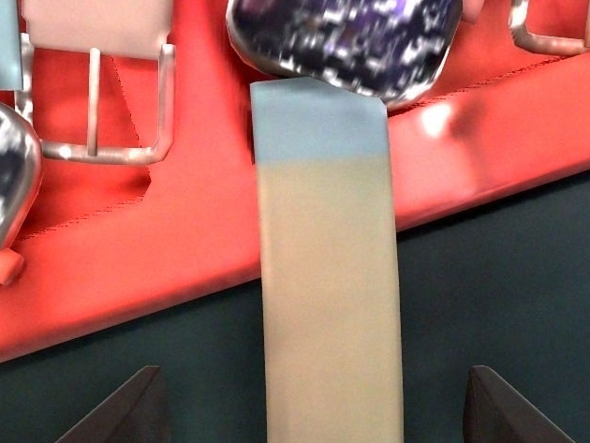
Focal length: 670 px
How far do you reckon the surface at (198, 254) is from the surface at (52, 128)? A rough figure will do.
Answer: roughly 4cm
How far does the camera sit from the surface at (324, 98)? A rough figure will do.
Answer: roughly 10cm
how far away is the surface at (198, 254) from the camera in this shot
A rough figure will do.
Answer: roughly 10cm
